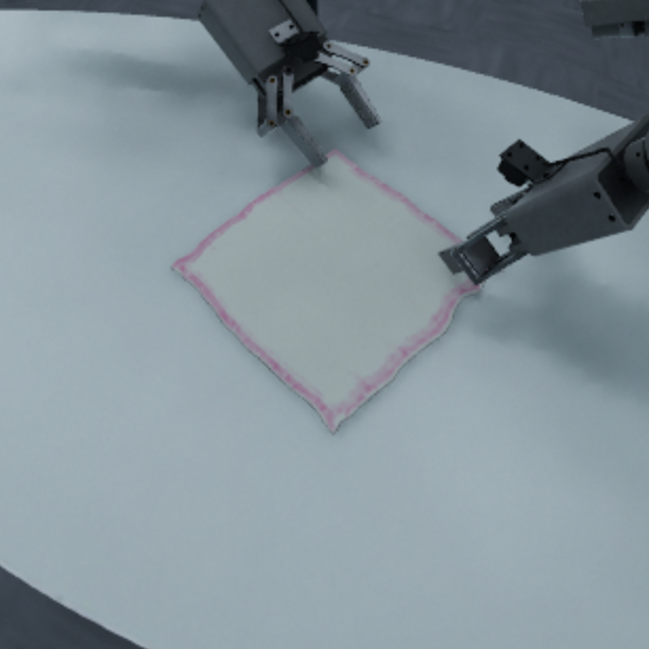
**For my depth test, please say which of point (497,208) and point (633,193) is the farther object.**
point (497,208)

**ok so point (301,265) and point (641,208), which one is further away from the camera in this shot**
point (301,265)

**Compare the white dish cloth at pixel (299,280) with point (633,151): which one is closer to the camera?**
point (633,151)

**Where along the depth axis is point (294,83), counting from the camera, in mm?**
517 mm

